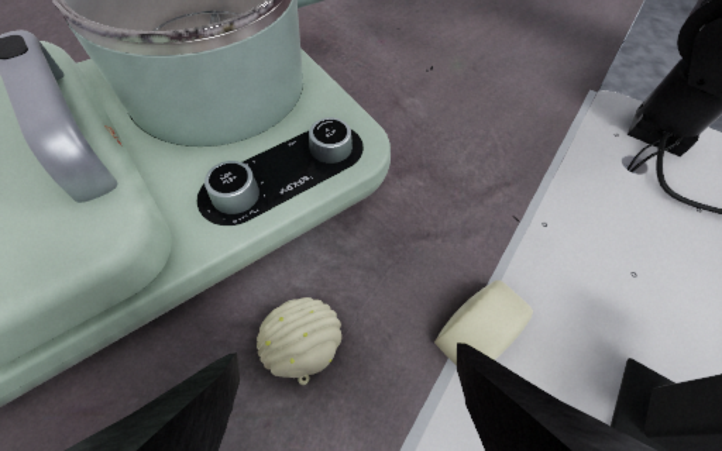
Input: What is the Euclidean distance between the green small pot located at (264, 66) and the plain cream bun located at (492, 313)?
Output: about 23.1 centimetres
Input: how far apart the spot at (31, 412) and the spot at (244, 300)
Output: about 14.8 centimetres
Input: Now find how far the spot at (457, 109) is from the spot at (542, 99).
Output: about 10.3 centimetres
Input: How distant is the spot at (223, 389) from the spot at (631, 219)?
Output: about 37.8 centimetres
Input: Compare the depth of the spot at (244, 300) and the plain cream bun located at (492, 313); which is closer to the camera?
Output: the plain cream bun located at (492, 313)
Input: i need the depth for the green small pot located at (264, 66)
Output: about 26.0 centimetres
Input: Looking at this photo, is the spot at (457, 109) farther from the camera than the spot at (26, 317)? (Y/N)
Output: Y
Input: Depth of the spot at (542, 99) from the viewer?
Output: about 42.4 centimetres
